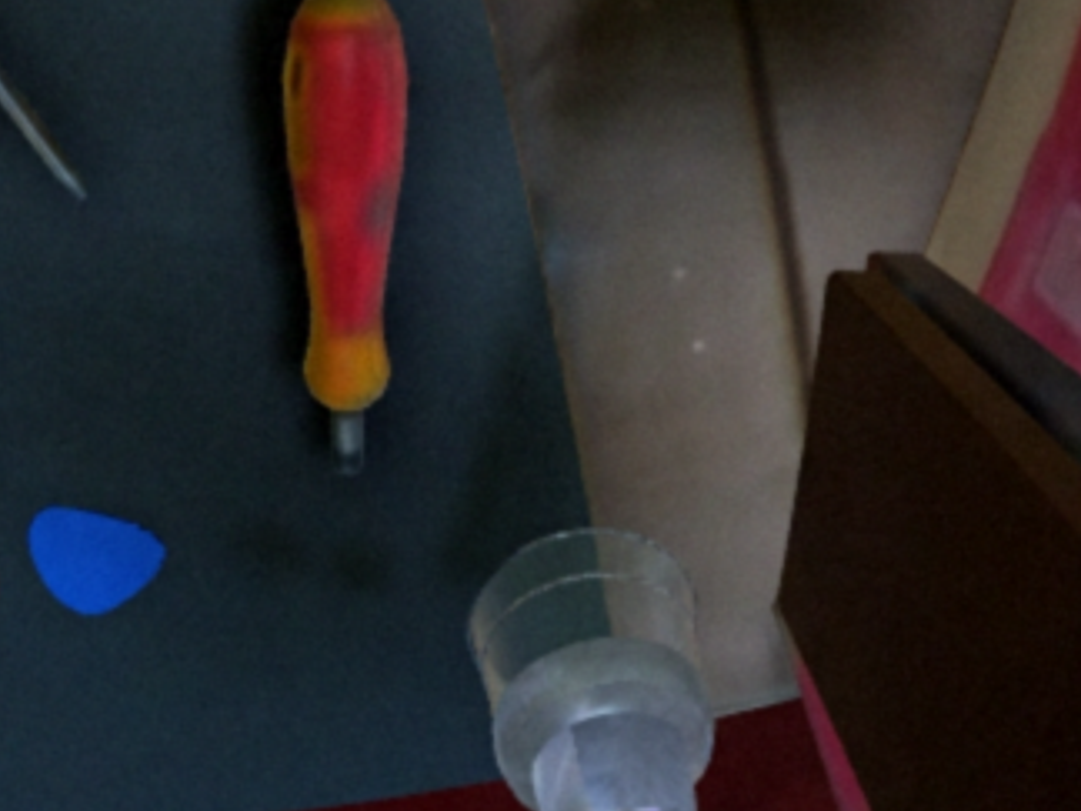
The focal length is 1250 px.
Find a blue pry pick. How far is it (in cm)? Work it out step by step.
Location: (108, 562)
Endpoints: (30, 529), (142, 585)
Apparent size = √((142 - 30)² + (585 - 529)²) = 125 px
Actual size ≈ 2.8 cm
Depth = focal length · actual size / apparent size = 1250 · 2.8 / 125 = 28.0 cm
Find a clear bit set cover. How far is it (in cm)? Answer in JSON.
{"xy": [615, 692], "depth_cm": 22.2}
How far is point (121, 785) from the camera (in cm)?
29.5
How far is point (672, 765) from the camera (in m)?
0.212
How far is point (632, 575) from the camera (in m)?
0.248
